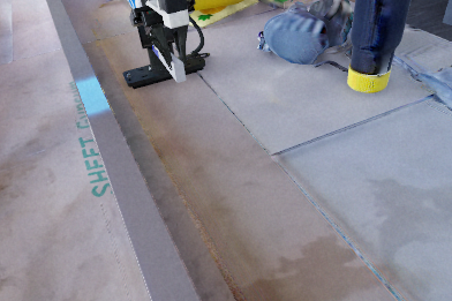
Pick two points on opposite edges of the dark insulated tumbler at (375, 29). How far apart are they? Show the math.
Actual size: about 9.3 cm
Opposite edges: (351, 24), (402, 35)
Size in pixels = sqrt((402 - 351)^2 + (35 - 24)^2) = 52 px
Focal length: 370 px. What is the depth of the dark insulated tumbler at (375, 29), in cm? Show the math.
Depth = focal length * actual size / size in pixels = 370 * 9.3 / 52 = 66.2 cm
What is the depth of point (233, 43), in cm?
102.1
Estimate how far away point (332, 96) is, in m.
0.78
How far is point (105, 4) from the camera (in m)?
1.40
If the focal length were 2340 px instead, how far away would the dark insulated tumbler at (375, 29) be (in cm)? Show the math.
Depth = focal length * actual size / size in pixels = 2340 * 9.3 / 52 = 418.5 cm
